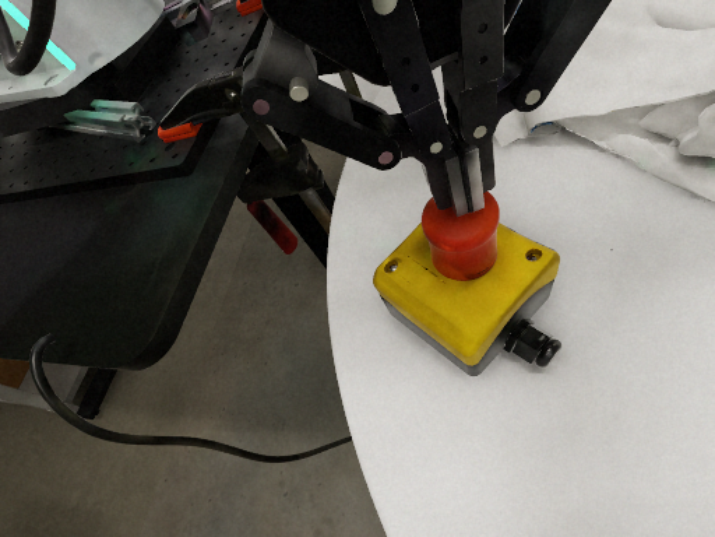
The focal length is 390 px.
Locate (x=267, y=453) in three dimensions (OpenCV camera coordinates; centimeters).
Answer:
(-22.7, 46.6, 98.6)

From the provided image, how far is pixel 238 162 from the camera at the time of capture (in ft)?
1.037

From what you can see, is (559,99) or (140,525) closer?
(559,99)

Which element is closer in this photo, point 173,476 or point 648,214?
point 648,214

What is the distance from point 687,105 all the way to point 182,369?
129.6cm

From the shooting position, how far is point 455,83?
12.9 centimetres

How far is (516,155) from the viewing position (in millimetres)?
319

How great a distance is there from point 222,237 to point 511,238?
4.673ft

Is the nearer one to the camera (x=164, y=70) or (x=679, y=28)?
(x=679, y=28)

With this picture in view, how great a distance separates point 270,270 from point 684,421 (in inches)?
48.09

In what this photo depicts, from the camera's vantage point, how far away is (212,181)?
30.3 cm

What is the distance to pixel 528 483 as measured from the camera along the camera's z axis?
0.200 m

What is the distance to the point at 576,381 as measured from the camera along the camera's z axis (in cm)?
21.8

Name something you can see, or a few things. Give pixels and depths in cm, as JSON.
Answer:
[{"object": "emergency stop box", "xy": [468, 288], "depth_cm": 20.2}]

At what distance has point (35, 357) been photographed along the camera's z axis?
0.231 metres

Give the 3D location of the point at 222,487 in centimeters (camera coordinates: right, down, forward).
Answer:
(-33.7, 54.6, 97.7)

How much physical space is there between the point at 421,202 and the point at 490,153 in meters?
0.170

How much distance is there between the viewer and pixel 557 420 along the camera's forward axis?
0.692ft
